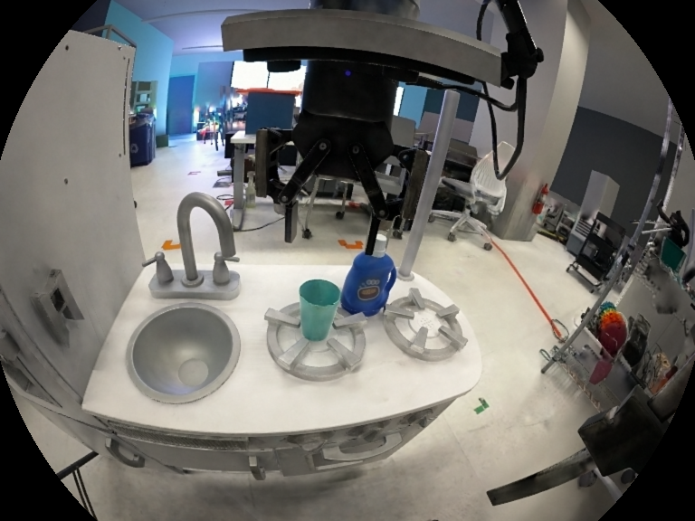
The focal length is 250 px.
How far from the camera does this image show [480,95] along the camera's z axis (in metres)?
0.139

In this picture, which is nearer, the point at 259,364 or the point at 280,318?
the point at 259,364

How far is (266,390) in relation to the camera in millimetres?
241

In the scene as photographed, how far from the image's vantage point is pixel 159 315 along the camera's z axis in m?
0.282

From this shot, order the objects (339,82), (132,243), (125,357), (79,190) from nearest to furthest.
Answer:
1. (339,82)
2. (79,190)
3. (125,357)
4. (132,243)

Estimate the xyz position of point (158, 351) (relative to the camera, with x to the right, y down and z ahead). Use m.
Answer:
(-0.274, 0.132, 0.273)

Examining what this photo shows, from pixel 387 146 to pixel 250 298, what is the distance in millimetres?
296

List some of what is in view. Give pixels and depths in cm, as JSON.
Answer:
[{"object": "faucet", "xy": [188, 256], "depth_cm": 31.0}, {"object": "teal cup", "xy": [316, 295], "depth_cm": 31.0}, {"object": "sink bowl", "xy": [179, 334], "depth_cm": 30.8}, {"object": "blue detergent bottle", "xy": [365, 280], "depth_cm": 33.3}, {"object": "white chair", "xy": [480, 195], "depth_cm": 167.3}]

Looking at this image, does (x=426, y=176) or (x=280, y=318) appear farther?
(x=426, y=176)

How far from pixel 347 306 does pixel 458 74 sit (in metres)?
0.316

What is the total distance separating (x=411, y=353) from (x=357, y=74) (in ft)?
1.055

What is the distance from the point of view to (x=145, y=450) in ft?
0.707

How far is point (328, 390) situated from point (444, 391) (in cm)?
14.9

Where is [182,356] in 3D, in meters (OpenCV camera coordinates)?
(-0.249, 0.145, 0.299)

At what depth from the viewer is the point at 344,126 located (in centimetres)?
17.4

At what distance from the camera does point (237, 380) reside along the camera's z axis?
0.242 meters

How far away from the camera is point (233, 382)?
23.8 cm

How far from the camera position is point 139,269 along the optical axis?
339 mm
